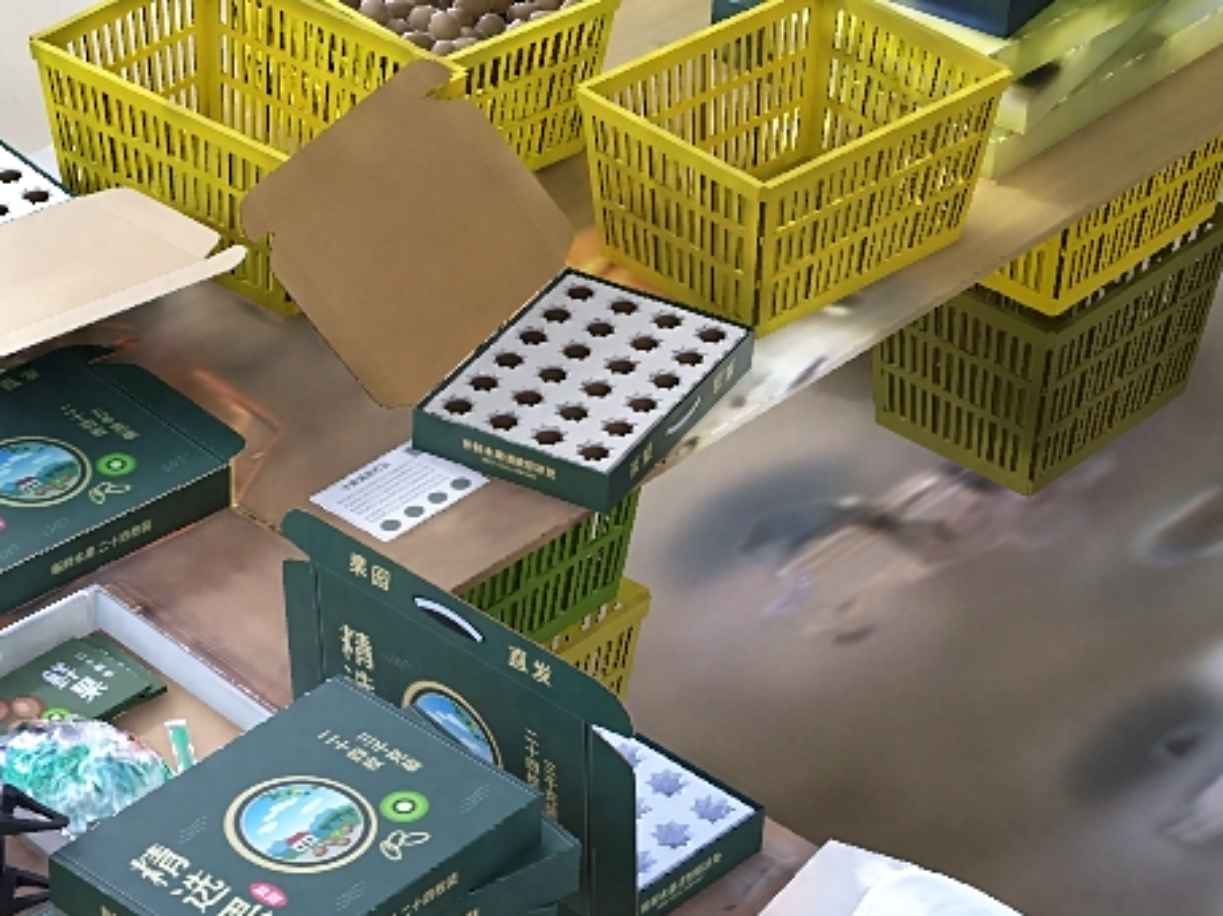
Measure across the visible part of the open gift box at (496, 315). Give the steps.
Physical size: about 65.9 cm
Edges: (299, 148), (664, 457)
Apparent size = sqrt((664 - 299)^2 + (457 - 148)^2) = 478 px
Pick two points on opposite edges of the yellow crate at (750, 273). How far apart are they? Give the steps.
Physical size: about 64.5 cm
Edges: (598, 242), (1005, 64)
Apparent size = sqrt((1005 - 598)^2 + (242 - 64)^2) = 444 px
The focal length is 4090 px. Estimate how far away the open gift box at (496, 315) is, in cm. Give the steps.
Depth = focal length * physical size / apparent size = 4090 * 65.9 / 478 = 563.9 cm
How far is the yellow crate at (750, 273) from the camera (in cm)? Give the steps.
Depth = focal length * physical size / apparent size = 4090 * 64.5 / 444 = 594.2 cm
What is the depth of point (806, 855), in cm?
491.7
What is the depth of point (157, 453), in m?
5.432
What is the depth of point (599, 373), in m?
5.645
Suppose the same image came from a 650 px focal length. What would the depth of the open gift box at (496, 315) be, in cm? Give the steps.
Depth = focal length * physical size / apparent size = 650 * 65.9 / 478 = 89.6 cm
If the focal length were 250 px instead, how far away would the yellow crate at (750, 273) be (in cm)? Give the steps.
Depth = focal length * physical size / apparent size = 250 * 64.5 / 444 = 36.3 cm
